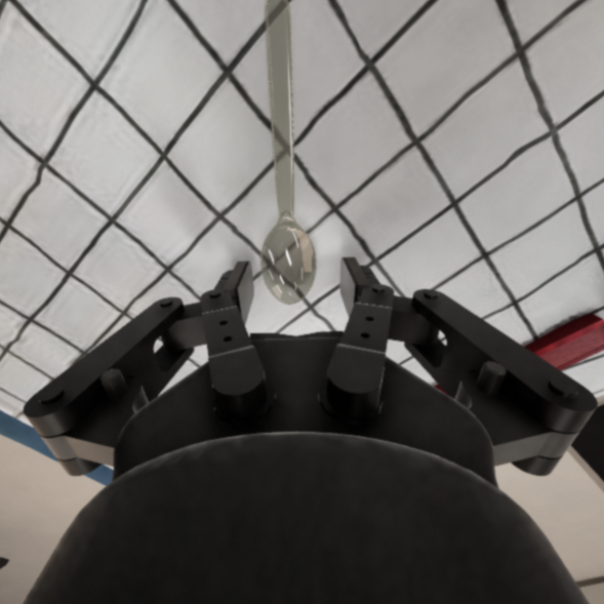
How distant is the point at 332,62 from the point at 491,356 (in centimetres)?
12.8

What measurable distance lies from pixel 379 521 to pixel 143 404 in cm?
7.8

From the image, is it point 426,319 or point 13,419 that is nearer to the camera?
point 426,319

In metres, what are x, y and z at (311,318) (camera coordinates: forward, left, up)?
(0.181, -0.005, -0.010)

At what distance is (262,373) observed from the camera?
6.4cm

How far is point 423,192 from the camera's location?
144mm

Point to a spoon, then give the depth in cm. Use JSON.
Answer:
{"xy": [280, 269], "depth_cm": 16.2}

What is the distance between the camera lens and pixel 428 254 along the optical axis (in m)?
0.16

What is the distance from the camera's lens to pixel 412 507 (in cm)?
2.7

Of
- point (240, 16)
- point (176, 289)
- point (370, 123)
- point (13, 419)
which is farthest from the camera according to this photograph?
point (13, 419)

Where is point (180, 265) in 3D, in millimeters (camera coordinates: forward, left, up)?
(160, 72, 22)

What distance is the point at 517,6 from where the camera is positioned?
0.11m

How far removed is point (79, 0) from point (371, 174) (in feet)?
0.46

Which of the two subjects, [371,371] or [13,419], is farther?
[13,419]

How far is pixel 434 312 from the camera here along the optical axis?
10.0 cm

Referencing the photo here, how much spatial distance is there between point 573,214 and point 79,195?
0.26 m

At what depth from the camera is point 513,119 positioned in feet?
0.43

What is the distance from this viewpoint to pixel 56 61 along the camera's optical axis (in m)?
0.11
